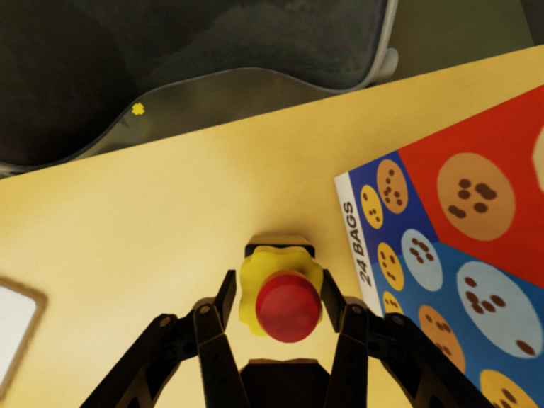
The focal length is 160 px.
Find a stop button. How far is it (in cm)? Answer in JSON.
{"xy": [292, 287], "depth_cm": 9.2}
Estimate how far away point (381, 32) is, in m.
0.176
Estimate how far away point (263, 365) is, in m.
0.069
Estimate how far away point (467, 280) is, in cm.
8.4
